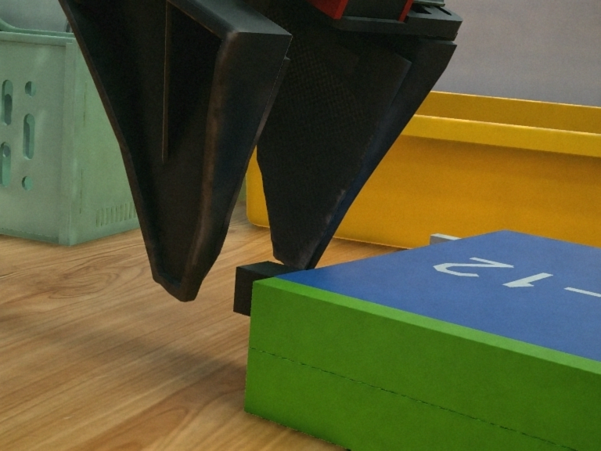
Give me the range from the camera to the point at column 253, row 326.
[A] 0.13 m [B] 0.29 m
B
Depth ordering question: the point at column 340, row 424 in front of the point at column 23, row 209 relative to the camera?
[A] Yes [B] No
A
Quick check: how far is the point at column 146, row 78 from the point at column 340, row 424?
[A] 0.37 m [B] 0.05 m [C] 0.10 m [D] 0.19 m
C
Which one is more in the foreground, the point at column 600, row 395 or the point at column 19, row 326?
[A] the point at column 600, row 395 [B] the point at column 19, row 326
A
Depth of the point at column 146, row 78 from the viewer?
[A] 0.43 m [B] 0.28 m [C] 0.18 m
B
Guess how far the point at column 570, row 416 is from the lens.
[A] 0.23 m [B] 0.13 m [C] 0.07 m [D] 0.42 m
A
